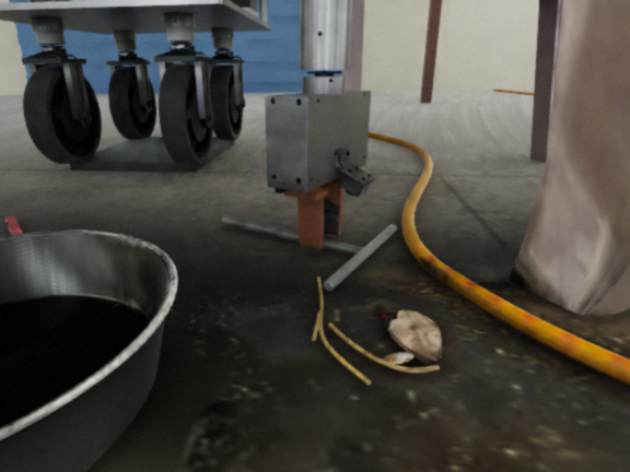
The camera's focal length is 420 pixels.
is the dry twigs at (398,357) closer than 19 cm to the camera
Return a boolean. false
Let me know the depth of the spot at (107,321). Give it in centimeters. ~29.0 cm
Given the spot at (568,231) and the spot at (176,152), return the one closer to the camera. the spot at (568,231)
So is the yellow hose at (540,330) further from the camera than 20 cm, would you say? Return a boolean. true
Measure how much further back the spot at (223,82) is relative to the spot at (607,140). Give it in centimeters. ~67.4 cm
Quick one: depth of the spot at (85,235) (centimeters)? ~32.2 cm
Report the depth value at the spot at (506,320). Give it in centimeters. ~34.1 cm
